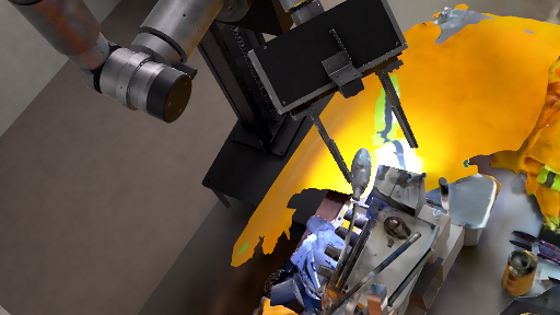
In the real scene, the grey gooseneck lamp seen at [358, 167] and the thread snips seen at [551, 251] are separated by 402mm, point to point.
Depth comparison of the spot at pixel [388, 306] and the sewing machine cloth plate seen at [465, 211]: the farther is the sewing machine cloth plate seen at [465, 211].
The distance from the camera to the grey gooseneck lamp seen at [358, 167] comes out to 817mm.
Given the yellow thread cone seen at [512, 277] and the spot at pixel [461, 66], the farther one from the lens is the spot at pixel [461, 66].
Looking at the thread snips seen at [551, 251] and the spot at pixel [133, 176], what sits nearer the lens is the thread snips seen at [551, 251].
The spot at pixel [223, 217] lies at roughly 1961mm from the camera.
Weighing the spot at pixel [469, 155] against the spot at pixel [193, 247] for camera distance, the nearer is the spot at pixel [469, 155].
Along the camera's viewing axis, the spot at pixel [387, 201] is 845mm out.
